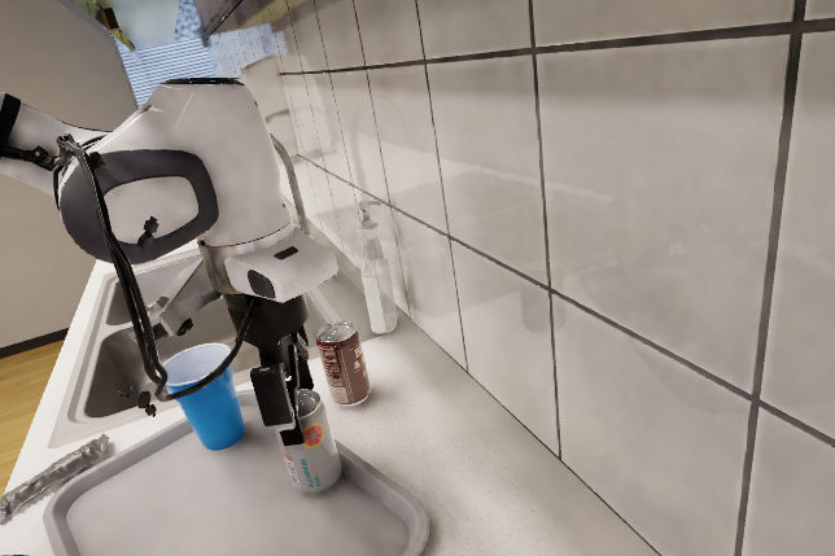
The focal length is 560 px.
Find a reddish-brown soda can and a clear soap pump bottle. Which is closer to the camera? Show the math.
Reddish-brown soda can: at (354, 390), depth ≈ 74.4 cm
Clear soap pump bottle: at (379, 292), depth ≈ 87.1 cm
Comparison: 74.4 < 87.1
Closer to the camera: reddish-brown soda can
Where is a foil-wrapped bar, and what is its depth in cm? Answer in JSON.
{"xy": [46, 481], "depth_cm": 71.8}
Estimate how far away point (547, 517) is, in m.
0.533
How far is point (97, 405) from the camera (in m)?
0.967
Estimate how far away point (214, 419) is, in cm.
69.6
